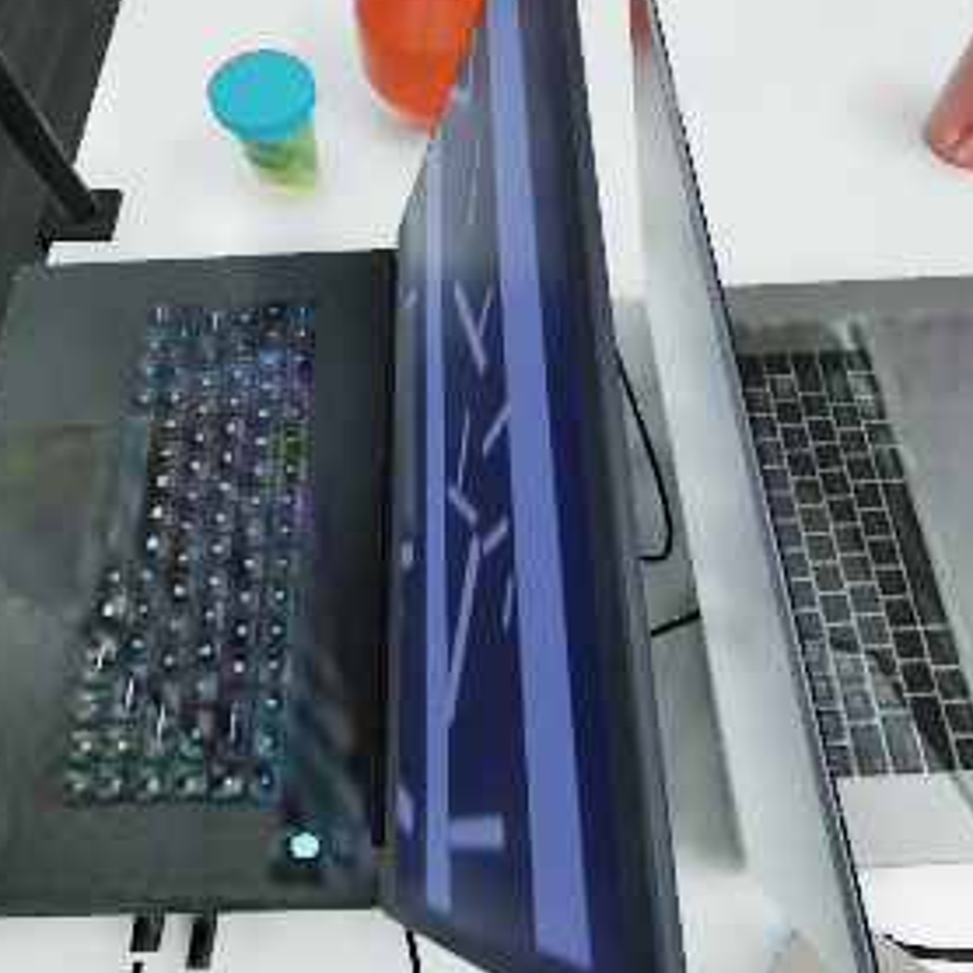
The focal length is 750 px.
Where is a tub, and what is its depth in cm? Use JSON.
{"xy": [271, 162], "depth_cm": 52.4}
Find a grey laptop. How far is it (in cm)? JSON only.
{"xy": [838, 446], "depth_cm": 46.9}
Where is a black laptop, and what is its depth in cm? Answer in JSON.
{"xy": [337, 579], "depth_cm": 42.1}
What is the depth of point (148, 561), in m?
0.429
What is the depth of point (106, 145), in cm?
58.4
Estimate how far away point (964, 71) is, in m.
0.528
